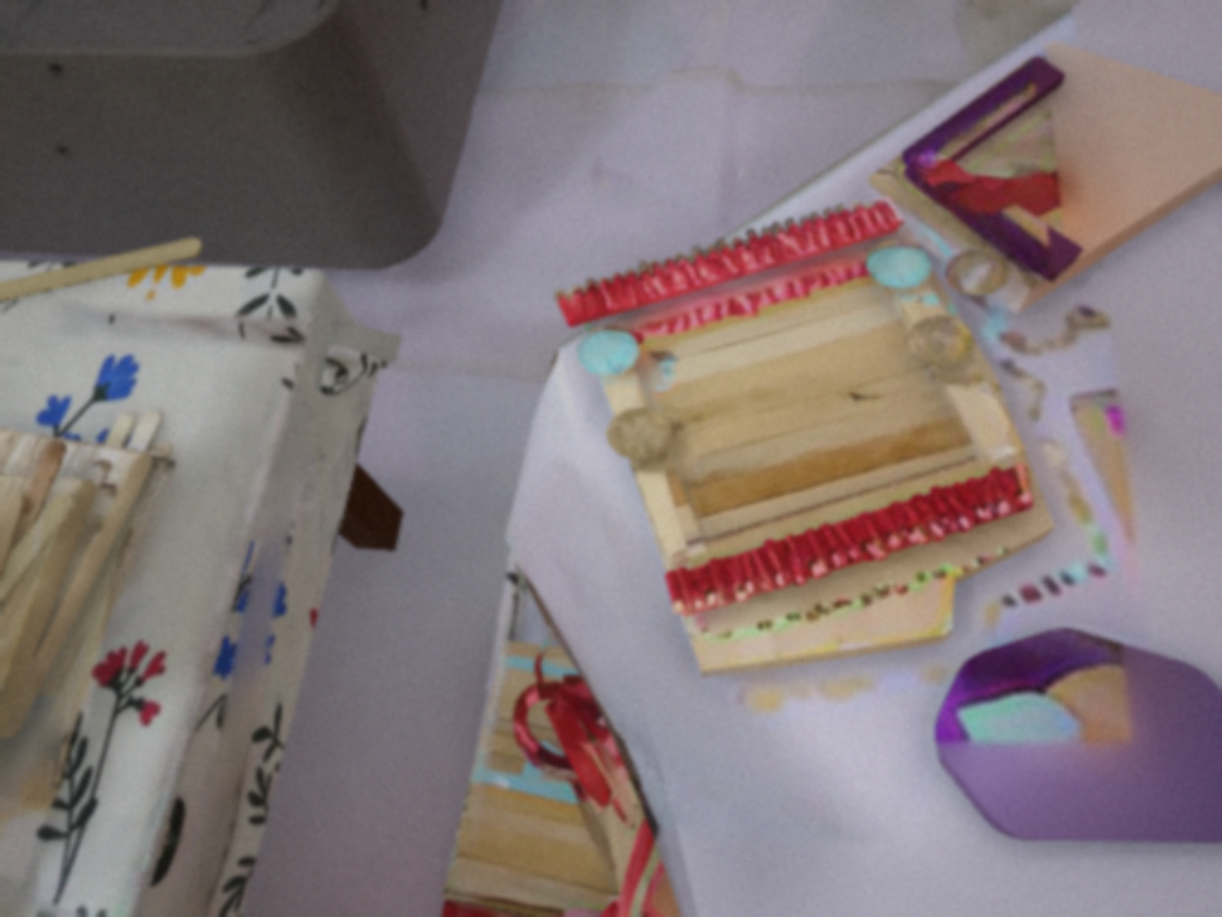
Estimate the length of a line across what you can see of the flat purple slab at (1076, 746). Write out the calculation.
Real span ≈ 5.7 cm
Edges: (1076, 630), (1076, 839)
Span in the image = 839 - 630 = 209 px
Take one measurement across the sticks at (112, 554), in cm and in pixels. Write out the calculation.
Real span ≈ 11.6 cm
Edges: (48, 696), (165, 442)
Span in the image = √((165 - 48)² + (696 - 442)²) = 280 px
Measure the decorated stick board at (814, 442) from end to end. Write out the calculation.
Real span ≈ 14.8 cm
Edges: (735, 236), (895, 649)
Span in the image = √((895 - 735)² + (649 - 236)²) = 443 px
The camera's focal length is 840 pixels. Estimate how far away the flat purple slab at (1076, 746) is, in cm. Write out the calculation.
Depth = focal length · real span / span in the image = 840 · 5.7 / 209 = 22.9 cm
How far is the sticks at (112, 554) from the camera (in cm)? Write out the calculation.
Depth = focal length · real span / span in the image = 840 · 11.6 / 280 = 34.8 cm
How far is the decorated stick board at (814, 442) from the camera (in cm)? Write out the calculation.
Depth = focal length · real span / span in the image = 840 · 14.8 / 443 = 28.1 cm
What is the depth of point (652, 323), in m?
0.300
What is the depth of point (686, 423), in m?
0.283
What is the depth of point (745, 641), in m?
0.251
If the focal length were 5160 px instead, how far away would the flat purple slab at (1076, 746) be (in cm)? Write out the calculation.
Depth = focal length · real span / span in the image = 5160 · 5.7 / 209 = 140.7 cm
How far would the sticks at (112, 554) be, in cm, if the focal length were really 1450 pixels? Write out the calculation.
Depth = focal length · real span / span in the image = 1450 · 11.6 / 280 = 60.1 cm
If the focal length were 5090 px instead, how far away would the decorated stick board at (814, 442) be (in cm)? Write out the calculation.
Depth = focal length · real span / span in the image = 5090 · 14.8 / 443 = 170.0 cm
